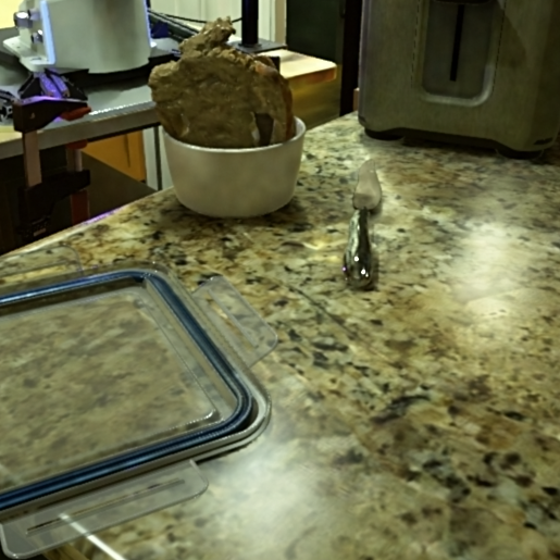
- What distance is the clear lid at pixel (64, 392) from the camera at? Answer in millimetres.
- 375 millimeters
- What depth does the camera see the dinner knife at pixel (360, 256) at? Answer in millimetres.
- 492 millimeters
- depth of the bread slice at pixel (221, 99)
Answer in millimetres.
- 524 millimeters
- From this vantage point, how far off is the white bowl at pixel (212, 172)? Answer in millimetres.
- 530 millimeters
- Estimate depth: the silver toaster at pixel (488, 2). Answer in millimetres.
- 616 millimeters
